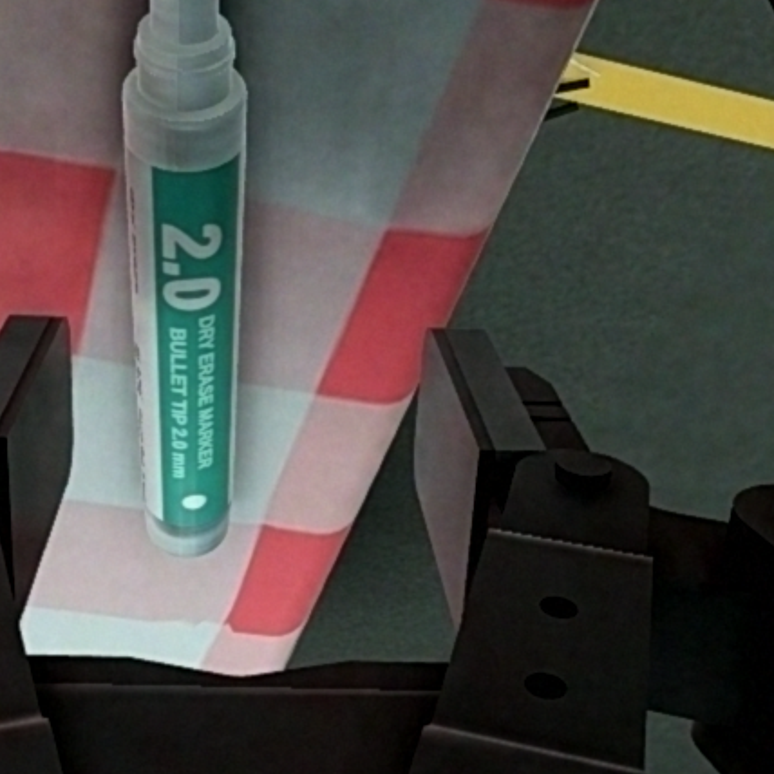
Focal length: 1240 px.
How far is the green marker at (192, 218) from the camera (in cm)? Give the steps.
Actual span ≈ 1.6 cm
Edges: (128, 218), (242, 218)
Span in pixels = 242 - 128 = 114 px
Distance = focal length × actual span / span in pixels = 1240 × 1.6 / 114 = 17.4 cm
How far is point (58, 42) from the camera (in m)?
0.17
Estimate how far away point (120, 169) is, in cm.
18.1
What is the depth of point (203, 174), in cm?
16.2
